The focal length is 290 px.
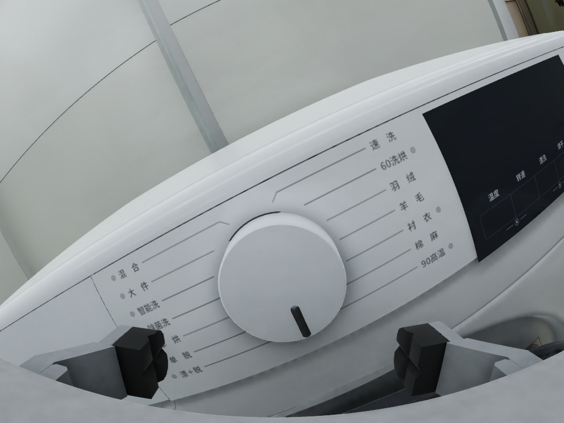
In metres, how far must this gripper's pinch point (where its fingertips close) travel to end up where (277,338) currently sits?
0.03

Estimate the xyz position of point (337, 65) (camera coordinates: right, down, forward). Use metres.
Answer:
(0.135, -0.352, 0.635)

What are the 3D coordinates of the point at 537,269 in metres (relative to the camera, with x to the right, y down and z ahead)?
(0.175, 0.040, 0.142)

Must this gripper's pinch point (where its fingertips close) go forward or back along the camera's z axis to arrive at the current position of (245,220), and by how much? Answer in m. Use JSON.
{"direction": "forward", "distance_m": 0.044}

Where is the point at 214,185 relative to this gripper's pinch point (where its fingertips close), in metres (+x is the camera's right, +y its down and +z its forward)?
(-0.031, -0.057, 0.046)

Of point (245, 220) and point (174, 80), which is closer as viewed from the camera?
point (245, 220)

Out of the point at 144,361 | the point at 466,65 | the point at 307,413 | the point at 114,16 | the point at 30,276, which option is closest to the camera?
the point at 144,361

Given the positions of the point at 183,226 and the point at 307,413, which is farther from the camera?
the point at 307,413

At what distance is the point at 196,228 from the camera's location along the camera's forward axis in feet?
0.43

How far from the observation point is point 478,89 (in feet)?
0.41

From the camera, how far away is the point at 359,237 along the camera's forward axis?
0.427ft

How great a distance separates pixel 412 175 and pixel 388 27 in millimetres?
694

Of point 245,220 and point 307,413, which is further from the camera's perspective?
point 307,413

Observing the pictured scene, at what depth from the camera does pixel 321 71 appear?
637 millimetres

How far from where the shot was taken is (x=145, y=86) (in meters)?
0.63

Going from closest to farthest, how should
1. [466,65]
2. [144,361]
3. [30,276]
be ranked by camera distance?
1. [144,361]
2. [466,65]
3. [30,276]

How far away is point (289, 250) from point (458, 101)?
117mm

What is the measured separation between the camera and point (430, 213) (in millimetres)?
130

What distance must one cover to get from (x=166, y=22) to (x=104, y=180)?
0.45 m

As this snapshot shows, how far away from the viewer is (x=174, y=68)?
604mm

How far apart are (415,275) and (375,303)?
0.079ft

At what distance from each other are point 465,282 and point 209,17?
2.352 feet

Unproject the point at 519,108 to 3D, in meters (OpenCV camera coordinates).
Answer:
(0.141, -0.061, 0.126)

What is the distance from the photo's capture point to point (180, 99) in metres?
0.64

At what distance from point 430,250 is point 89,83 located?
2.801 ft

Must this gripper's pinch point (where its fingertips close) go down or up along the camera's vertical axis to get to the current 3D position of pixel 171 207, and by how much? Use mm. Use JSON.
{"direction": "up", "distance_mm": 47}

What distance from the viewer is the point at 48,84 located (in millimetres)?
609
